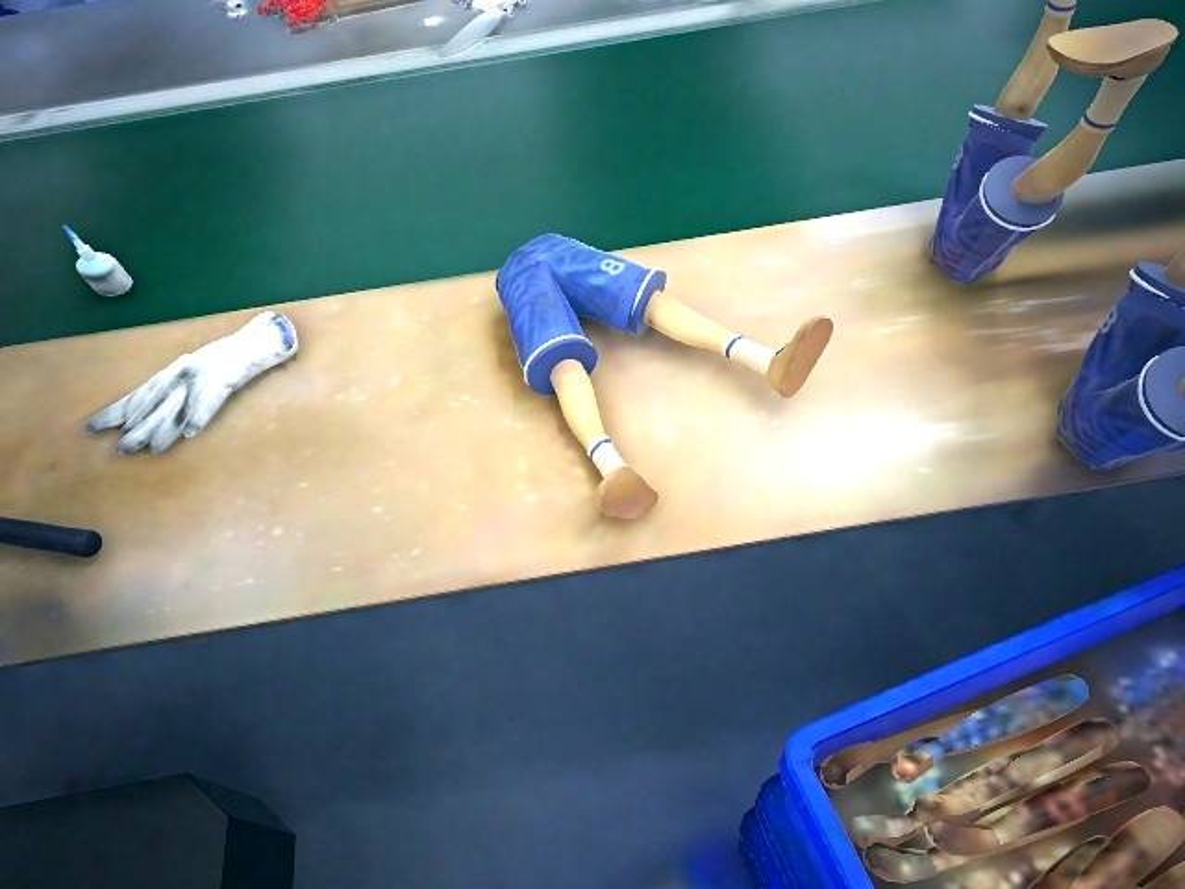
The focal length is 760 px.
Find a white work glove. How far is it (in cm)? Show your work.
Location: (197, 389)
Edges: (116, 445), (292, 324)
Size in the image = sqrt((292 - 116)^2 + (445 - 324)^2) = 214 px
True size: about 18.4 cm
Depth = focal length * true size / size in the image = 760 * 18.4 / 214 = 65.3 cm
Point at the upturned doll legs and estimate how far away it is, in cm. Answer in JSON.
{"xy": [993, 171], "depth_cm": 60.6}
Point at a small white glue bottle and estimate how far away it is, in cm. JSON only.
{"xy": [117, 278], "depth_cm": 79.0}
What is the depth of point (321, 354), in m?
0.720
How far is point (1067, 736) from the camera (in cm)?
59.9
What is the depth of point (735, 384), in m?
0.661
